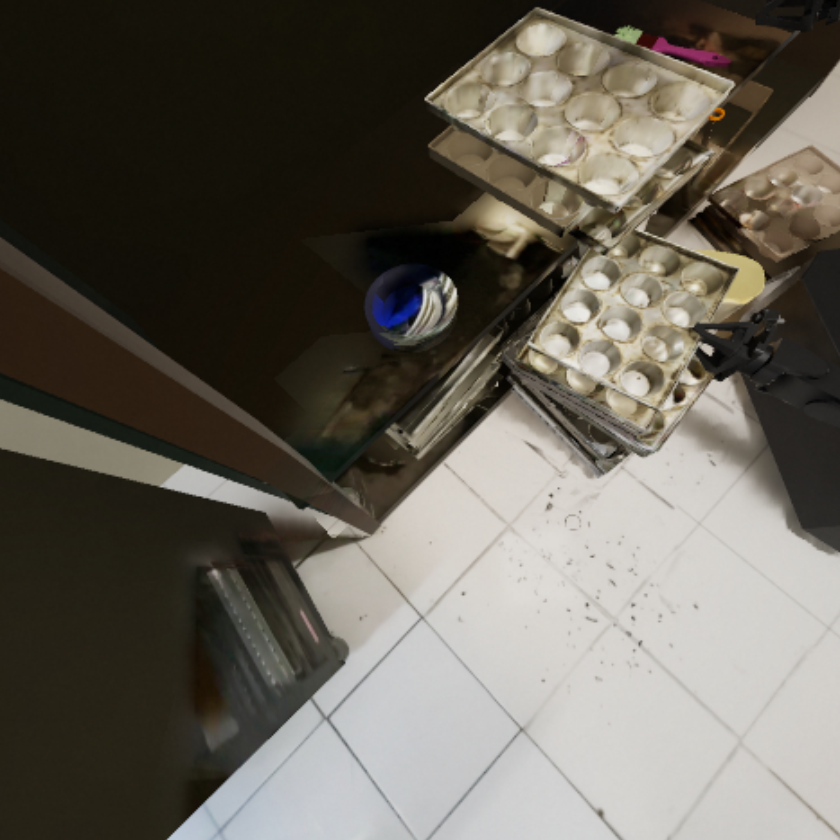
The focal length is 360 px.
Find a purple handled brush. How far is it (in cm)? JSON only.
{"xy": [686, 54], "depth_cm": 66.2}
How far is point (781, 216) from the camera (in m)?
1.006
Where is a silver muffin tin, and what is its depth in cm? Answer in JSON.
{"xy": [605, 324], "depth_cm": 72.3}
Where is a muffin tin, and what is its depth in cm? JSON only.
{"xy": [803, 184], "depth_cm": 99.8}
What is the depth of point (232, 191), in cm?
59.6
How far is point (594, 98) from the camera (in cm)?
52.7
